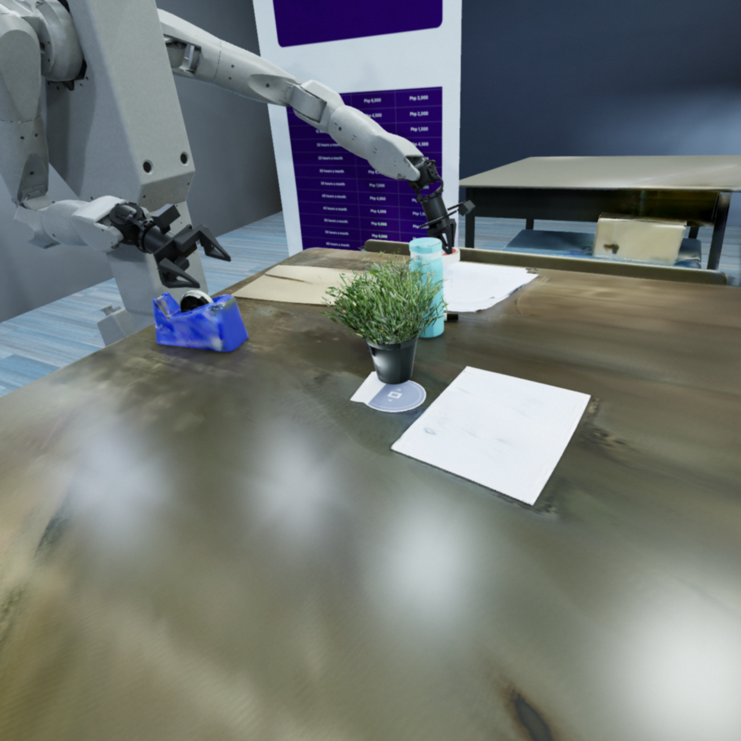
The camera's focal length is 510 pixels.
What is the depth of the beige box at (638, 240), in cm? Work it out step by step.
Actual size: about 18.2 cm
Endpoints: (636, 259), (641, 215)
Size in pixels = sqrt((641 - 636)^2 + (259 - 215)^2) = 44 px
Distance = focal length * actual size / size in pixels = 510 * 18.2 / 44 = 211.0 cm
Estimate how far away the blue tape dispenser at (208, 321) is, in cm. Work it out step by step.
Actual size: about 19.9 cm
Endpoints: (154, 320), (243, 323)
Size in pixels = sqrt((243 - 154)^2 + (323 - 320)^2) = 89 px
Distance = focal length * actual size / size in pixels = 510 * 19.9 / 89 = 114.0 cm
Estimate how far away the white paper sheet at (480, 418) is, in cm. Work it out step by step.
Actual size: about 22.3 cm
Endpoints: (435, 400), (563, 451)
Size in pixels = sqrt((563 - 435)^2 + (451 - 400)^2) = 138 px
Distance = focal length * actual size / size in pixels = 510 * 22.3 / 138 = 82.4 cm
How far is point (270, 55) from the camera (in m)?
1.922
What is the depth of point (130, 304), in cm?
142.0
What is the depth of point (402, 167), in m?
1.335
